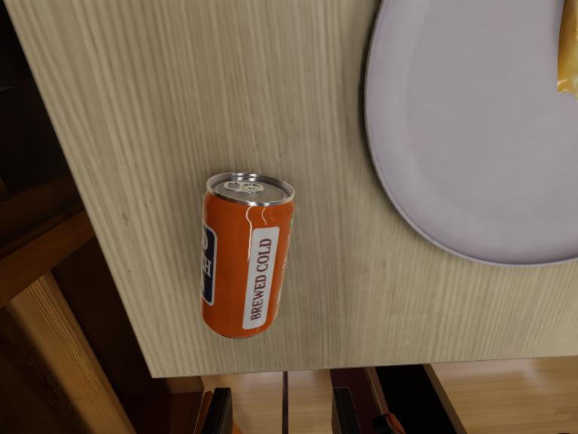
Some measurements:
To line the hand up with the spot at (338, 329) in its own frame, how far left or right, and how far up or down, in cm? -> Right 4.8 cm and down 4.5 cm.
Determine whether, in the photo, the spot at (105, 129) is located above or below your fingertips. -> Above.
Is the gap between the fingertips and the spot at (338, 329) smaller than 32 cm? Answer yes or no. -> Yes.
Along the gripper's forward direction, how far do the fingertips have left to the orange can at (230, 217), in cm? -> 4.0 cm.
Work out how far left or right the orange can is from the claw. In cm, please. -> Left 2.9 cm.
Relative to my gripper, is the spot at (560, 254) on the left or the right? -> Right.
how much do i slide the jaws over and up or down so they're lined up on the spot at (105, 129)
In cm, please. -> Left 12.0 cm and up 12.9 cm.
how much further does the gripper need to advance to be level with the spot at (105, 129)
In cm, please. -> 8.6 cm.
